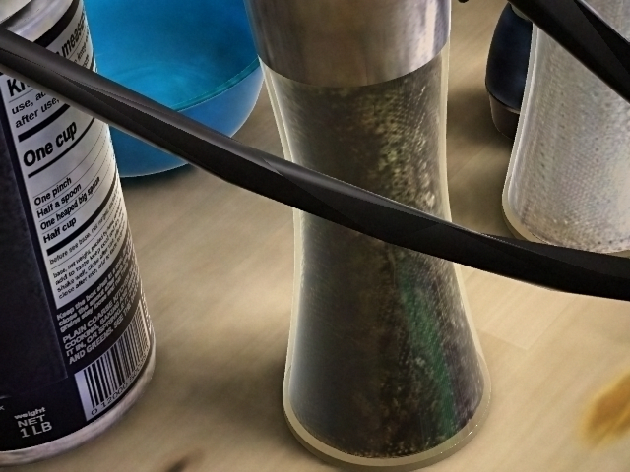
viewer distance to the point at (330, 26) = 35.6 cm
camera range to the point at (612, 45) = 12.6 cm
estimated depth of the point at (267, 202) = 54.8 cm
the point at (239, 348) distance from lens = 49.2 cm
shallower of the point at (473, 23) and the point at (139, 236) = the point at (139, 236)
the point at (185, 42) depth (from camera) = 61.5 cm
